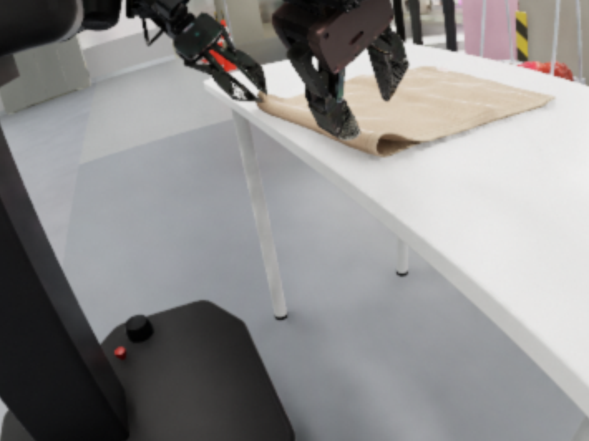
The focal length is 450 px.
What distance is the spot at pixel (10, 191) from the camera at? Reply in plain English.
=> About 54.3 cm from the camera.
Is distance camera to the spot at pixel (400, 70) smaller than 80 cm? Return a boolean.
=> true
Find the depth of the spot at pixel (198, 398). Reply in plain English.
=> Around 81.6 cm.
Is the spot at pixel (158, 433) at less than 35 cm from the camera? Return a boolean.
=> false
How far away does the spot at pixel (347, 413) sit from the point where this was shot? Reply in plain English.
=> 109.7 cm or so.
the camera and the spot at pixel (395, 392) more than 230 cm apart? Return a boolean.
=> false
